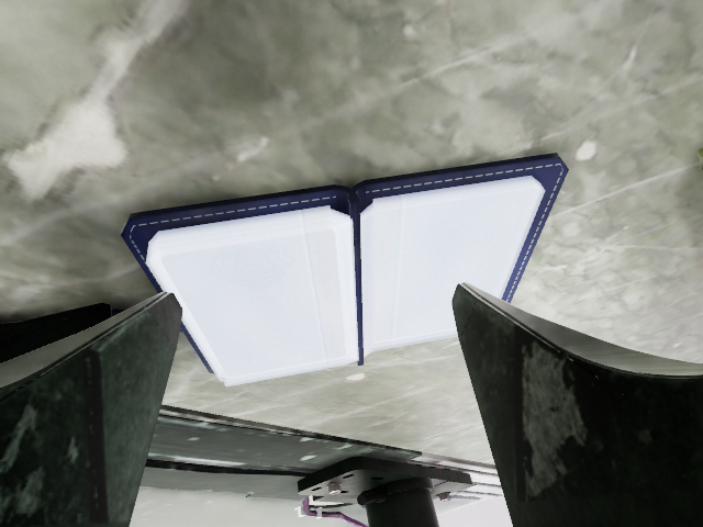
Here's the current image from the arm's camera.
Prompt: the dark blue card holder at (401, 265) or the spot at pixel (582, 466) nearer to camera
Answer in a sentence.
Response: The nearer to the camera, of the dark blue card holder at (401, 265) and the spot at pixel (582, 466), is the spot at pixel (582, 466).

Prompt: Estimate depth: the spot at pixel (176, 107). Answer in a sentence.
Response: Along the camera's viewing axis, the spot at pixel (176, 107) is 11.0 centimetres out.

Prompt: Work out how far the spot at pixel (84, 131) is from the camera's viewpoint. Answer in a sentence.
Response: Along the camera's viewing axis, the spot at pixel (84, 131) is 11.0 centimetres out.

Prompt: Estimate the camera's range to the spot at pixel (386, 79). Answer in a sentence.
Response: The depth at the spot at pixel (386, 79) is 11.4 centimetres.

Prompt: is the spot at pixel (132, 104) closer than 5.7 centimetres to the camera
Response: no

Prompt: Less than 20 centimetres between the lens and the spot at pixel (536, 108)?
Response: yes

